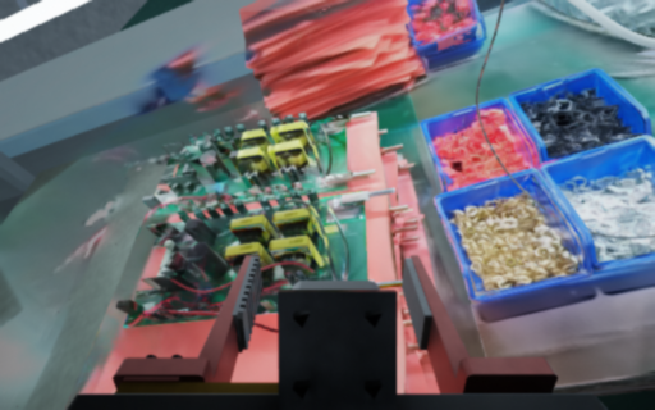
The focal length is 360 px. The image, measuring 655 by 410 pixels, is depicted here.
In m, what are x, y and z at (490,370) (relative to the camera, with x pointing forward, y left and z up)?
(0.107, -0.048, -0.048)

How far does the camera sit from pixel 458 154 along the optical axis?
0.493 m

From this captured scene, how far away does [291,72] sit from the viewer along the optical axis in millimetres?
663

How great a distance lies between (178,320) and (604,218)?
46.8 cm

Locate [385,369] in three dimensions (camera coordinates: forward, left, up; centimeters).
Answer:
(8.3, -1.3, -3.7)

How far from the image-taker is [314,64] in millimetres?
647

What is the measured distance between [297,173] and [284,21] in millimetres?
368

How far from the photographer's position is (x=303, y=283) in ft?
0.316

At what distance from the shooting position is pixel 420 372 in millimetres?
342

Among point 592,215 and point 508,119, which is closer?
point 592,215

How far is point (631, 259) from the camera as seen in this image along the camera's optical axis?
0.350m

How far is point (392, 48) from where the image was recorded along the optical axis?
64.5cm

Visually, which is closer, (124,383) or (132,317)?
(124,383)

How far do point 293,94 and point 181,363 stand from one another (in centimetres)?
63.0

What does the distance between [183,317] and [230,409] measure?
11.83 inches

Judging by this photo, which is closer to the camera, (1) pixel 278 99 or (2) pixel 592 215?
(2) pixel 592 215

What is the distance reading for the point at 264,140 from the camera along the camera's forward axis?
46.1cm
